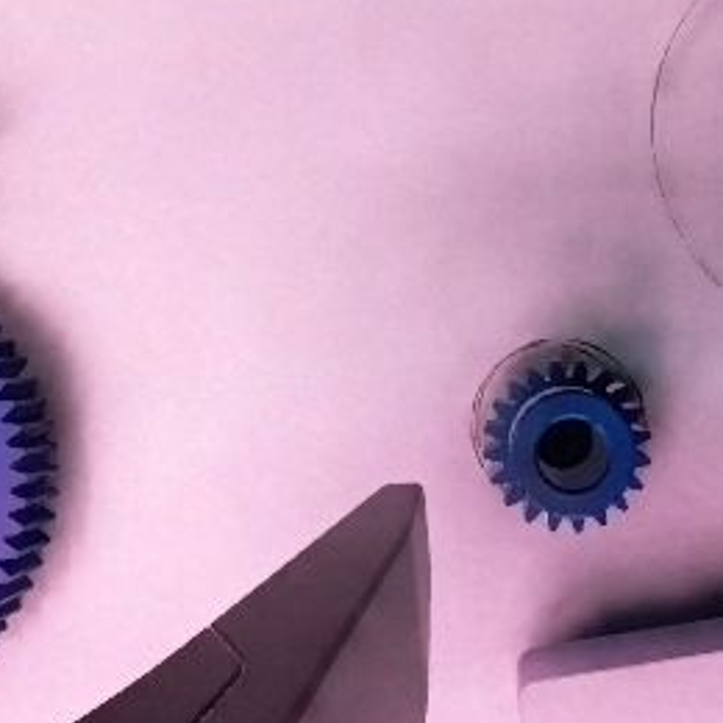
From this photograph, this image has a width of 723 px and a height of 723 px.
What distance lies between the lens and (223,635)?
0.077 metres

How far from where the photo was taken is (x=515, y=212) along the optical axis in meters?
0.145

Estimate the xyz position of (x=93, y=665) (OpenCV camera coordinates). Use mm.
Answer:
(-36, 40, 154)

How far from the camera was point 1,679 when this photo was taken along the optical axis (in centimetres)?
15.6

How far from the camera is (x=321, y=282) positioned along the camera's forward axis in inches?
5.87

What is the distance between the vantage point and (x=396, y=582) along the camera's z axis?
0.089 metres

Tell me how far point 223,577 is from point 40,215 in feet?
0.190

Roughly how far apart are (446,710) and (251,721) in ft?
0.292

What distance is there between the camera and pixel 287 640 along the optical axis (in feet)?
0.244

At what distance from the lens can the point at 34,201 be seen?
155 millimetres

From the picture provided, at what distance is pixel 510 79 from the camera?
145mm

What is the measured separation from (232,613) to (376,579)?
0.011 m

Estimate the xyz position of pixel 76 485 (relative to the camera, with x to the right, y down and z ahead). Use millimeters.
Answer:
(-39, 16, 154)

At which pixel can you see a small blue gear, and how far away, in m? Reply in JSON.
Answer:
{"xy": [613, 415], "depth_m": 0.123}

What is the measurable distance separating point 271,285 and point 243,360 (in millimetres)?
11
